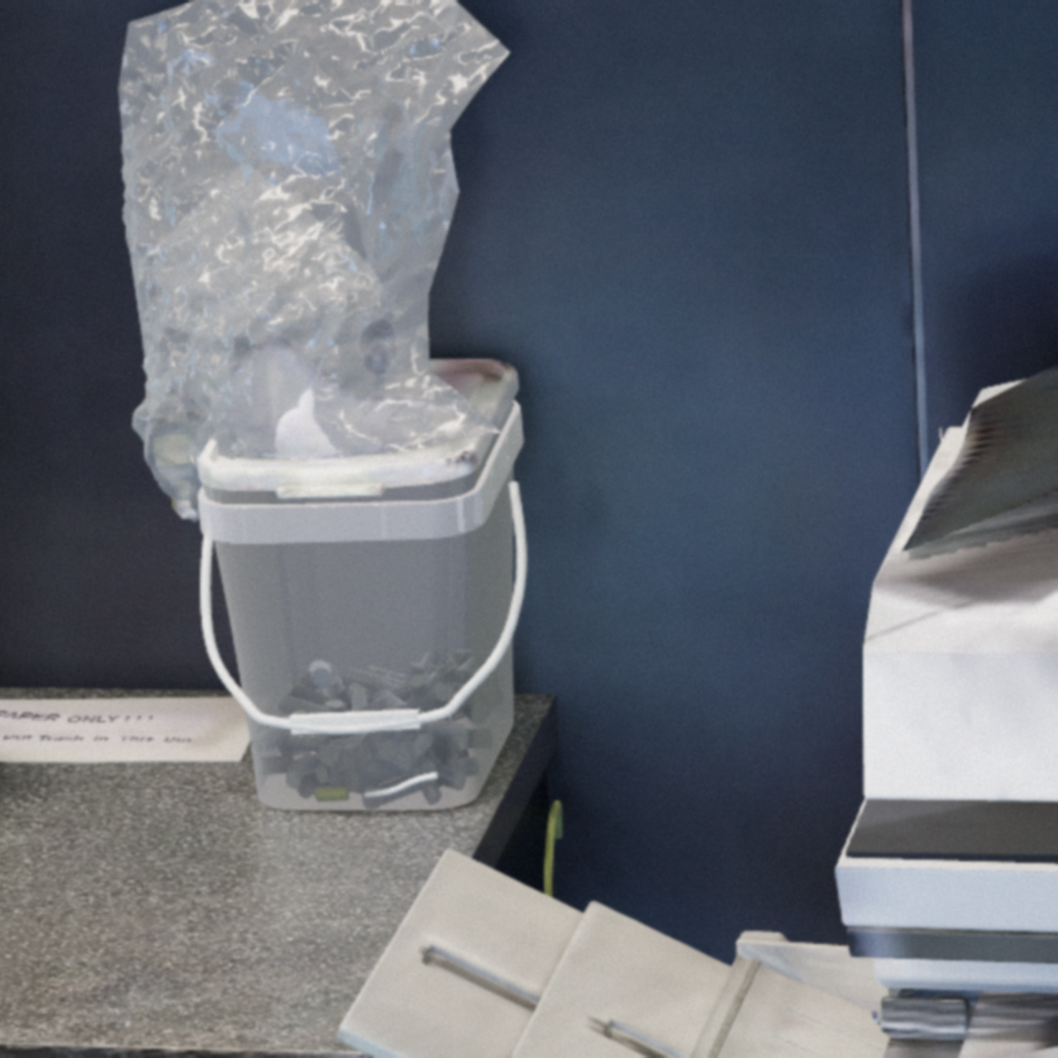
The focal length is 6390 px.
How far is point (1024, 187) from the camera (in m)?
4.247
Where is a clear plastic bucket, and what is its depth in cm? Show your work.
Position in the image: (390, 696)
Endpoints: (201, 613), (522, 603)
Span in pixels = √((522 − 201)² + (613 − 603)²) = 321 px
Real span ≈ 21.8 cm
Distance = focal length × real span / span in pixels = 6390 × 21.8 / 321 = 434.0 cm
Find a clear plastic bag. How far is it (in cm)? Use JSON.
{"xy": [291, 276], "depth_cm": 420.1}
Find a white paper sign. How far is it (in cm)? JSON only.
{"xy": [131, 721], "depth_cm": 444.8}
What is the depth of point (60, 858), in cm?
421.2
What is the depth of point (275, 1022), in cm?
392.1
